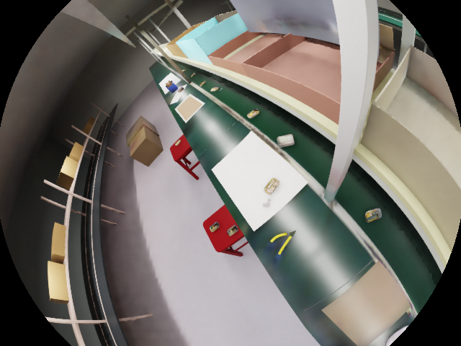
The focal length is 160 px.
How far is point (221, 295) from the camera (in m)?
1.316
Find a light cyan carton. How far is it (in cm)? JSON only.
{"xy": [207, 41], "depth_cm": 60.8}
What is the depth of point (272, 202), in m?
0.755
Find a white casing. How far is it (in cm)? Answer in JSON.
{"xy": [284, 142], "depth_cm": 82.7}
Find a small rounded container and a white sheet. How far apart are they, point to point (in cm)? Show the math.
Small rounded container: pixel (268, 187), depth ≈ 78.3 cm
White sheet: pixel (262, 163), depth ≈ 86.6 cm
Gap across the image ≈ 12.6 cm
Depth gap = 86.6 - 78.3 = 8.3 cm
Straight-line distance = √(gap across the image² + depth gap²) = √(12.6² + 8.3²) = 15.1 cm
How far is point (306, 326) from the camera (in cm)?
42.2
